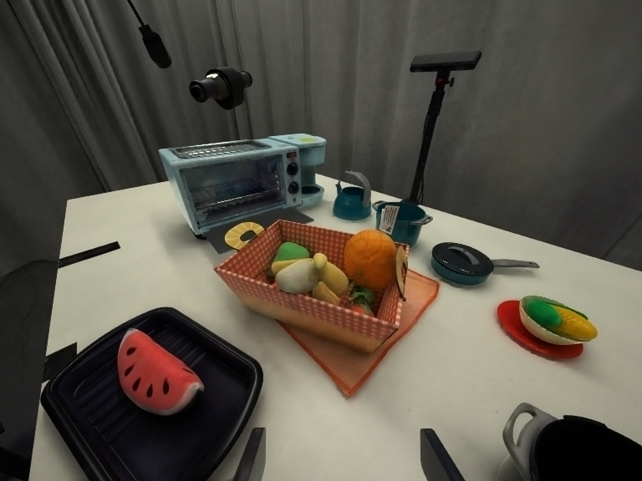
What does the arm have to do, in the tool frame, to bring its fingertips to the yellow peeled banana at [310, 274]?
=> 26 mm to the left / 74 mm up / 154 mm forward
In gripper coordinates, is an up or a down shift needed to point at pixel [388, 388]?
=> down
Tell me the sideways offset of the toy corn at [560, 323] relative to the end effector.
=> 313 mm to the right
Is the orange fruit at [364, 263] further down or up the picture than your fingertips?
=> up
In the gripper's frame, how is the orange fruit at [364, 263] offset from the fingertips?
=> 52 mm to the right / 85 mm up / 198 mm forward
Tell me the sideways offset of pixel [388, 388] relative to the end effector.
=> 74 mm to the right
